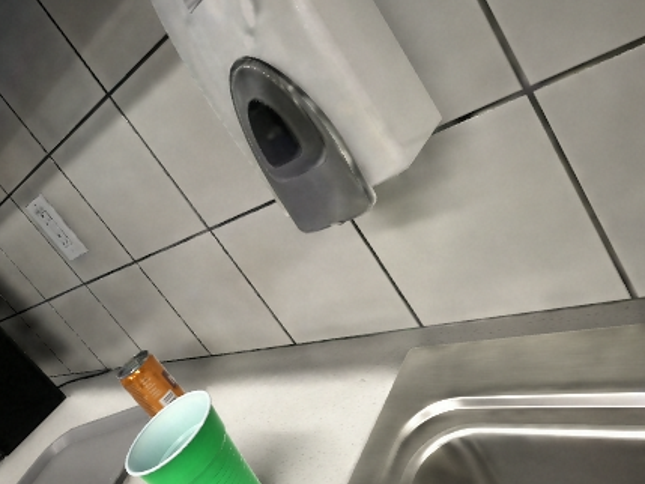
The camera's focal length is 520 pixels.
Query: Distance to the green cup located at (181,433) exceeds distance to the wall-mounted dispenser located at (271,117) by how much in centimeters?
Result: 13.1
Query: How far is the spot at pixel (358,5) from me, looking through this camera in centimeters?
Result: 37.8
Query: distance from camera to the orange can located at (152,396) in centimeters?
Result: 69.1
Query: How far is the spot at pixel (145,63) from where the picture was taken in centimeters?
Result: 53.3
